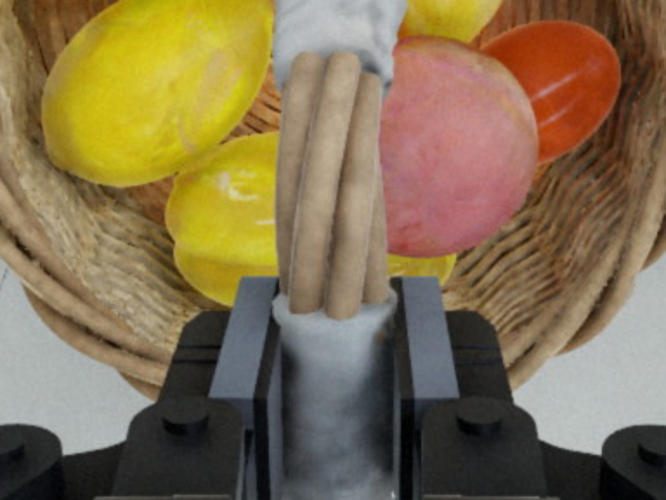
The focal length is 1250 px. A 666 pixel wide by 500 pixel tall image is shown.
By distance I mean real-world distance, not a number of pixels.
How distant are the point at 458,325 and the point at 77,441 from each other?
33.6cm

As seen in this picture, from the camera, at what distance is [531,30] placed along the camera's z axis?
365 millimetres

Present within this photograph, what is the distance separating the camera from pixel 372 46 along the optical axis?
0.509ft

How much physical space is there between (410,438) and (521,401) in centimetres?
33.2

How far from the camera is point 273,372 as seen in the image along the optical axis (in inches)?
5.78

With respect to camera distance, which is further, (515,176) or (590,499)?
(515,176)

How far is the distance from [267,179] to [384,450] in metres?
0.208

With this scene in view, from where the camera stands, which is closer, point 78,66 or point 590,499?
point 590,499

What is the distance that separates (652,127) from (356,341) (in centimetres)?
21.1

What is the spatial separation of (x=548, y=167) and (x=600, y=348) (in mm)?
82

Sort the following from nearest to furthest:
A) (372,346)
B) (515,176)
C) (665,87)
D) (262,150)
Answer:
1. (372,346)
2. (515,176)
3. (665,87)
4. (262,150)

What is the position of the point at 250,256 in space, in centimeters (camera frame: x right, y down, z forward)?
(-2.4, 0.2, 36.3)

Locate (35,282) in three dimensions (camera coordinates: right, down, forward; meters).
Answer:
(-0.075, 0.008, 0.319)

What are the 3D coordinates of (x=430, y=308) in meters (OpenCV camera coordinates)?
(0.013, 0.007, 0.161)

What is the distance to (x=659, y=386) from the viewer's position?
462 mm

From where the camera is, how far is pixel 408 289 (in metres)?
0.166

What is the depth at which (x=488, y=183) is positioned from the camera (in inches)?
12.61

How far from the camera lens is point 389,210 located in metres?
0.324

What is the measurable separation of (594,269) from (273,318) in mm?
185

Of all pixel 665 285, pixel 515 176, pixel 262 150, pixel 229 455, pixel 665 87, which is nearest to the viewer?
pixel 229 455

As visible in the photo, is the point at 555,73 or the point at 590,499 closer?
the point at 590,499

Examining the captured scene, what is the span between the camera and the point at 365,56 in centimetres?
15.5

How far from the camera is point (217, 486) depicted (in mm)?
122
